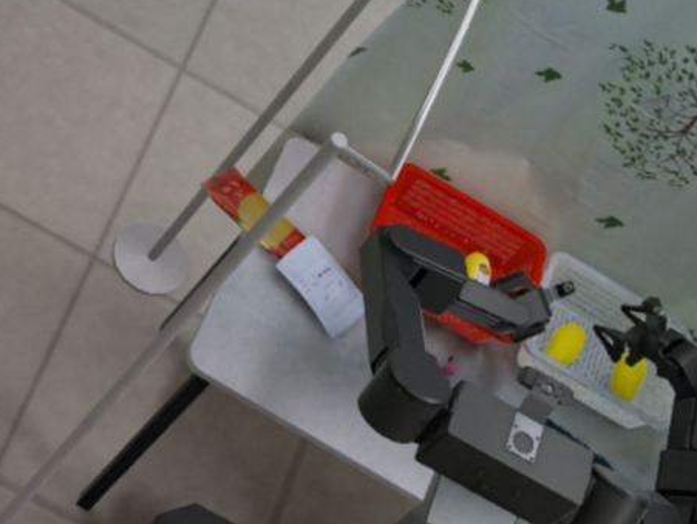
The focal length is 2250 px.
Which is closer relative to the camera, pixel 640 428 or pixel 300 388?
pixel 300 388

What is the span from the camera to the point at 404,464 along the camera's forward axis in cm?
418.0

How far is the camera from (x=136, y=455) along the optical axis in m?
4.454

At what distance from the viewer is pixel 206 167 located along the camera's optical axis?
206.15 inches

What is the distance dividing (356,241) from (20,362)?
0.855 metres

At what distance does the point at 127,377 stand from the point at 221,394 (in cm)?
133.6

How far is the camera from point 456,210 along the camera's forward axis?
4.425 meters

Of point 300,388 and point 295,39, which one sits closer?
point 300,388

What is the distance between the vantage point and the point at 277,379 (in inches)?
162.99

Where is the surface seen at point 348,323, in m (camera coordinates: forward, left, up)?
(4.262, 0.000, -0.117)

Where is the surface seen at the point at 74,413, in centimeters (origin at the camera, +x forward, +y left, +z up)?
(477.7, 58.2, -32.2)

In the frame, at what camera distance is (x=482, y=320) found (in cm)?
403.9

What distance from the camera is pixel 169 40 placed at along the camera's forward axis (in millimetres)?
5361

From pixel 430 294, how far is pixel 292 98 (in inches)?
62.04

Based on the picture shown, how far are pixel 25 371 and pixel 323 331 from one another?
0.838 meters

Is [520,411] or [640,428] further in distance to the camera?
[640,428]

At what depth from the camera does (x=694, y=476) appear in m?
4.058
